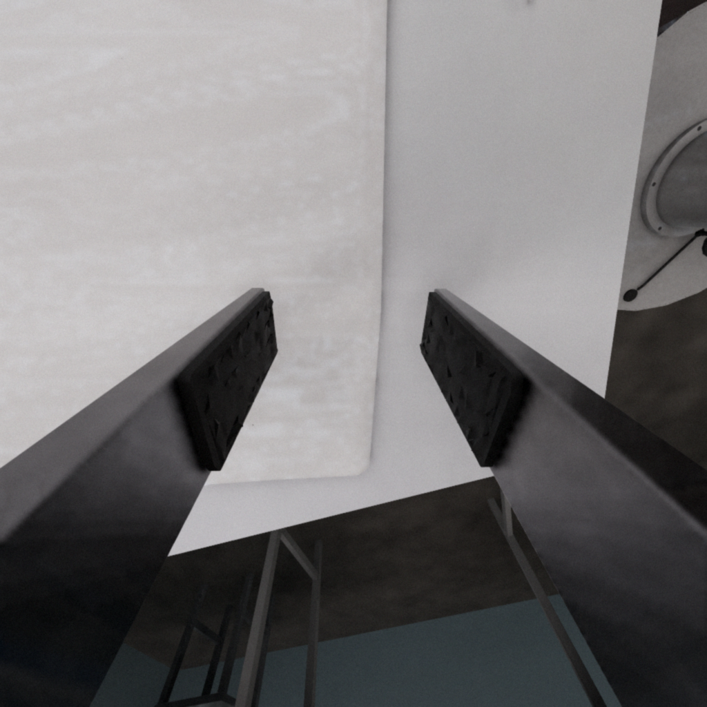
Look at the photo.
Operator: Estimate depth: the spot at pixel (351, 543). Answer in a sentence.
Robot: The z-distance from the camera to the spot at pixel (351, 543) is 1.48 m.
Operator: Estimate depth: the spot at pixel (355, 345). Answer in a sentence.
Robot: The z-distance from the camera to the spot at pixel (355, 345) is 0.13 m.
Operator: Estimate depth: the spot at pixel (158, 107). Answer in a sentence.
Robot: The z-distance from the camera to the spot at pixel (158, 107) is 0.09 m.
Operator: Estimate depth: the spot at pixel (150, 224). Answer in a sentence.
Robot: The z-distance from the camera to the spot at pixel (150, 224) is 0.10 m.
Operator: Estimate depth: the spot at pixel (202, 291). Answer in a sentence.
Robot: The z-distance from the camera to the spot at pixel (202, 291) is 0.11 m.
Operator: Estimate depth: the spot at pixel (0, 199). Answer in a sentence.
Robot: The z-distance from the camera to the spot at pixel (0, 199) is 0.10 m.
Operator: Is the spot at pixel (114, 574) less than 0.02 m from the camera? (yes/no)
Robot: No.
Operator: Measure the spot at pixel (158, 107) to the spot at pixel (114, 574), straight line. Answer in a sentence.
Robot: Measured in 3D, the distance from the spot at pixel (158, 107) to the spot at pixel (114, 574) is 0.12 m.
